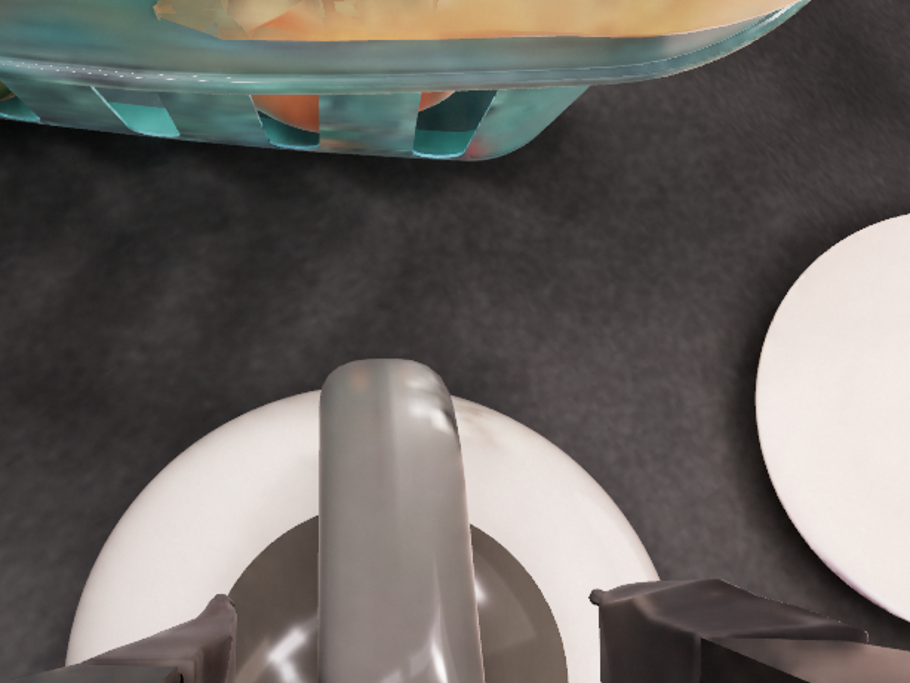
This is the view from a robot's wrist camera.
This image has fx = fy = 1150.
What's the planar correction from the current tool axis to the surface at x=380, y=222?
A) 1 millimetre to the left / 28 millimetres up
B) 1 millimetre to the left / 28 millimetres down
A
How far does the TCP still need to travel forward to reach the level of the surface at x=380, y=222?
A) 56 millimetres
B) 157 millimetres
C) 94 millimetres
B
